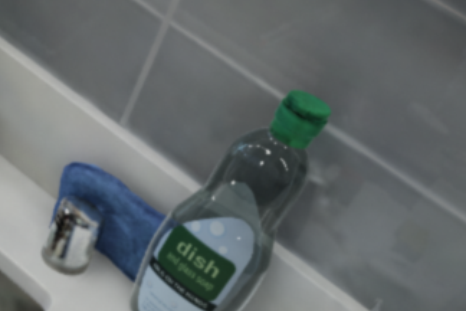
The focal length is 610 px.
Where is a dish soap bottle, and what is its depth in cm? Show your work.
Pixel: (233, 228)
Opposite edges: (175, 206), (268, 268)
Apparent span = √((268 − 175)² + (268 − 206)²) = 112 px
Physical span ≈ 8.1 cm
Depth = focal length × physical span ÷ apparent span = 610 × 8.1 ÷ 112 = 44.1 cm
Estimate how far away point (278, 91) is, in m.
0.438
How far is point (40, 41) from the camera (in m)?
0.537
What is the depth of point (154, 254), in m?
0.469
